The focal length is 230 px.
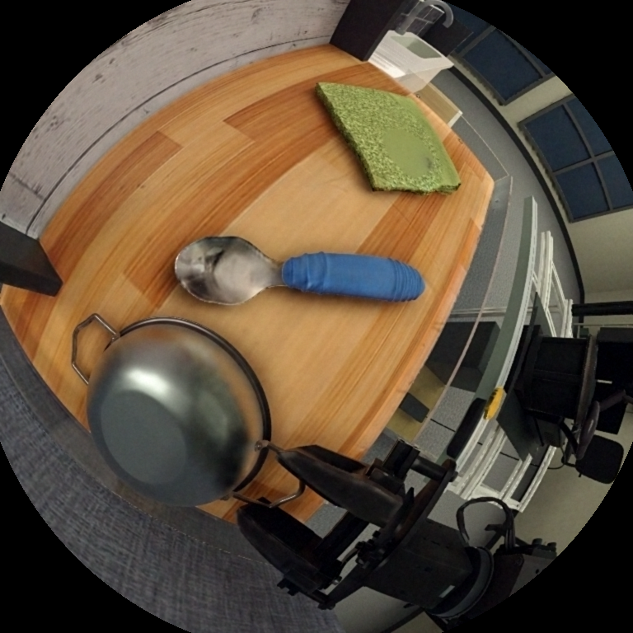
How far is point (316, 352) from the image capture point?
0.388ft

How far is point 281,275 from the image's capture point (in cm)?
11.1

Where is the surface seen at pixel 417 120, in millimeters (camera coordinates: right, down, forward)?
(88, -170, 140)

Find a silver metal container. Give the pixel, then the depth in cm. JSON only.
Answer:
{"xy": [207, 407], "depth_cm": 7.0}

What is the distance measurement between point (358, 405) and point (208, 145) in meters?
0.17

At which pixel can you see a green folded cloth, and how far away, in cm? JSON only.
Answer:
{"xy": [386, 142], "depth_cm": 12.8}

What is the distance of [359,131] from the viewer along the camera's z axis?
12.2 centimetres

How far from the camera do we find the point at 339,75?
131mm

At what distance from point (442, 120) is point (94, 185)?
0.32 meters

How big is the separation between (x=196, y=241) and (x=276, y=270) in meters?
0.04

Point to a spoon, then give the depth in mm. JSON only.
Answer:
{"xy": [198, 264], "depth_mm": 96}

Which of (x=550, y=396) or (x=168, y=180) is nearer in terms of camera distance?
(x=168, y=180)

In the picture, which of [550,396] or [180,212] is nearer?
[180,212]

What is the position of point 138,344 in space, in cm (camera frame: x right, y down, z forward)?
(-6.7, 1.0, 7.0)

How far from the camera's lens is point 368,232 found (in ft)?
0.42

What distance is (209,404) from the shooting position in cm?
7.1

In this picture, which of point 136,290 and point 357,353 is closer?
point 136,290

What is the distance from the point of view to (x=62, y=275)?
0.244 feet

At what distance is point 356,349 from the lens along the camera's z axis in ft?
0.41

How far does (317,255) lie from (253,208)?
4.3cm
